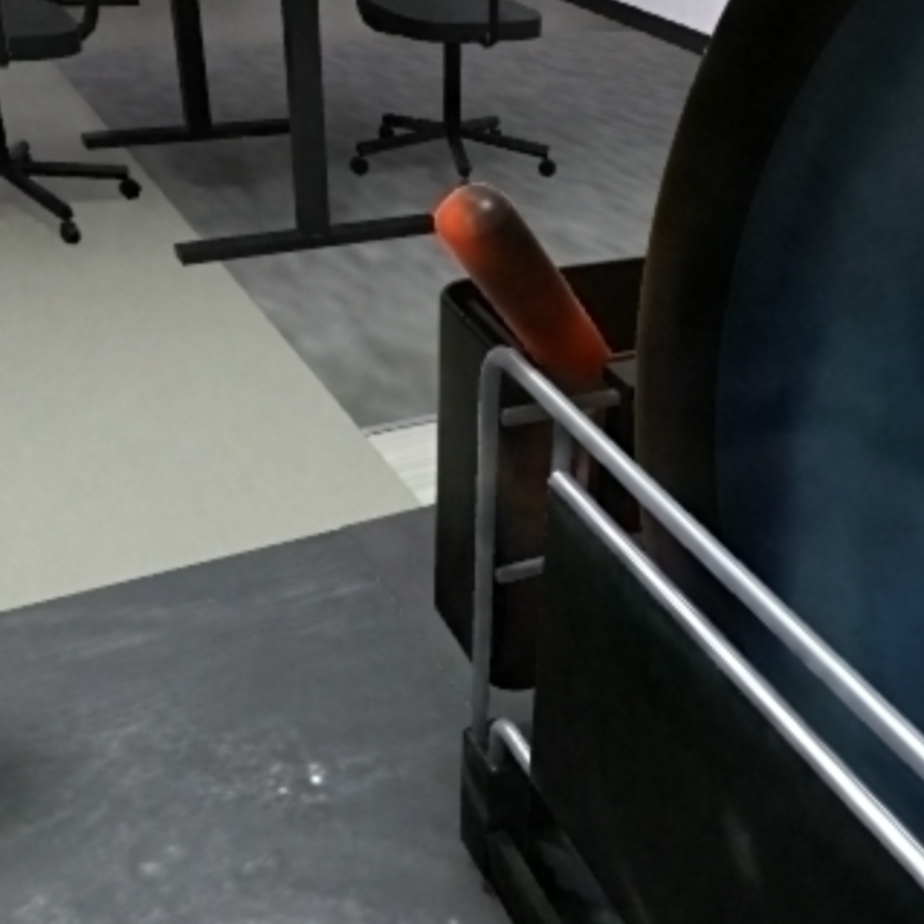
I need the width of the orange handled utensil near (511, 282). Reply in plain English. Around 0.6 inches across.
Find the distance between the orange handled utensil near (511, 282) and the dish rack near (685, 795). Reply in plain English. Roughly 4.2 inches in a straight line.
